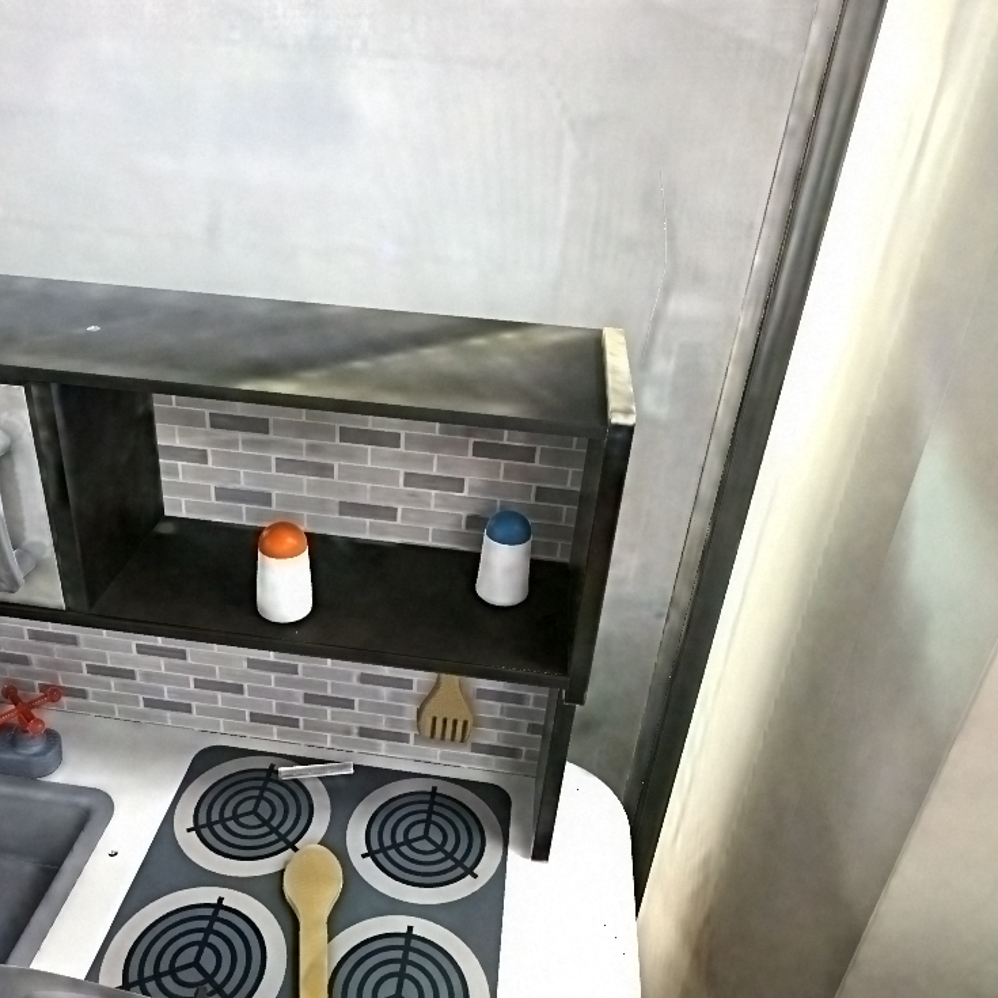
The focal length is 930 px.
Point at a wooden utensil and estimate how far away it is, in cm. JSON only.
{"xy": [303, 884], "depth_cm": 64.4}
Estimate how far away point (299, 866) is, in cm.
65.8
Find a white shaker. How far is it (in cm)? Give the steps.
Position in the image: (505, 553)
Edge pixels: (500, 605), (507, 510)
Span in the image = √((507 − 500)² + (605 − 510)²) = 95 px
Real span ≈ 6.2 cm
Distance from the camera = focal length × real span ÷ span in the image = 930 × 6.2 ÷ 95 = 60.7 cm
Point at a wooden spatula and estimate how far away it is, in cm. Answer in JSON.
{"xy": [436, 712], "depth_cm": 72.3}
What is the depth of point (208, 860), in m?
0.668
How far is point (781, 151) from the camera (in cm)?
71.0
